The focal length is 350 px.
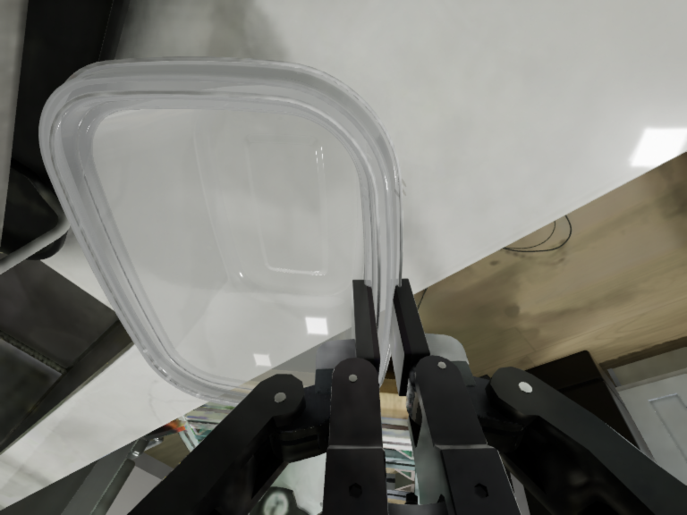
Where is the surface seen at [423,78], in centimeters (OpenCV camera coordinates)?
(3.3, -7.3, 14.3)

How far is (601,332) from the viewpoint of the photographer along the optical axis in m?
1.383

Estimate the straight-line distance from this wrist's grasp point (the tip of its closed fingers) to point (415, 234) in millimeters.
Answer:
63

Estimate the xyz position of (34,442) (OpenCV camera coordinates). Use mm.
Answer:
(-391, 234, 440)

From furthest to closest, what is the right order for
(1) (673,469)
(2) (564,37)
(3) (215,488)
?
1. (1) (673,469)
2. (2) (564,37)
3. (3) (215,488)

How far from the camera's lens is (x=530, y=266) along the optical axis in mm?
1263

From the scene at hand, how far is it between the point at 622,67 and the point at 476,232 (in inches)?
3.30

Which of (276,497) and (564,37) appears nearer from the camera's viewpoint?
(564,37)

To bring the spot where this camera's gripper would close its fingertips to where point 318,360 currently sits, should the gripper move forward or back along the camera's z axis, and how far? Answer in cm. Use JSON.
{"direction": "back", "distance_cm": 3.2}

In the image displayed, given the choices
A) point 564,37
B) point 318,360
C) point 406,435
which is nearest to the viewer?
point 318,360

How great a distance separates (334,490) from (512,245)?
4.283ft

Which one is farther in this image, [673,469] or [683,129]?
[673,469]

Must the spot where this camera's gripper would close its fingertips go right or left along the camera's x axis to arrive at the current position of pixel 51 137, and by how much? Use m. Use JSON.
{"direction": "left", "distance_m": 0.101}

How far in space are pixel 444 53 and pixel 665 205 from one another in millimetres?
1330

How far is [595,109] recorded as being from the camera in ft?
0.458

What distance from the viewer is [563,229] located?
1161 mm

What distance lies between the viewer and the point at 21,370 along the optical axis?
740mm

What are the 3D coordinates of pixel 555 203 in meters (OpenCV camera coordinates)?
(0.100, -0.025, 0.164)

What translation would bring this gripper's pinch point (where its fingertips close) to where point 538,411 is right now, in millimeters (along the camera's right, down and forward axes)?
(31, 21, -53)

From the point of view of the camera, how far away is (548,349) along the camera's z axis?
4.848 feet

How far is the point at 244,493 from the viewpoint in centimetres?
8.1

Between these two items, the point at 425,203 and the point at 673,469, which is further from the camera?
the point at 673,469

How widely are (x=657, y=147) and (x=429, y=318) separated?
1.393 meters

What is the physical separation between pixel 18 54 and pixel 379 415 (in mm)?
134

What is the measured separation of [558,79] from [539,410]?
0.125 m

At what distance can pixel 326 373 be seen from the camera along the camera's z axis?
98mm

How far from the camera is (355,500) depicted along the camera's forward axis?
0.064m
